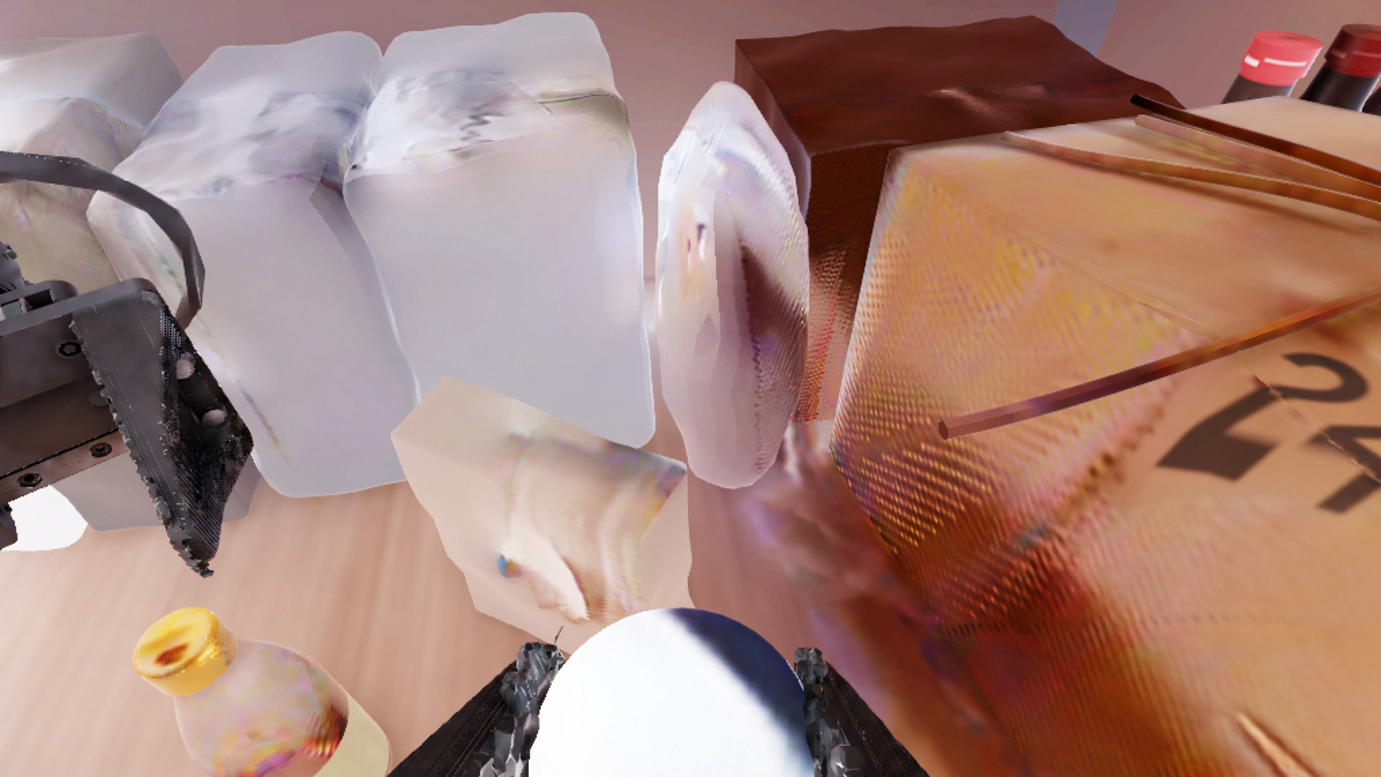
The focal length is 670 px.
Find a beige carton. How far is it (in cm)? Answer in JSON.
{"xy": [542, 487], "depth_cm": 33.1}
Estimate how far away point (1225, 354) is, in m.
0.21
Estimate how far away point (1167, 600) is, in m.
0.28
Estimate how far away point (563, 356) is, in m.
0.50
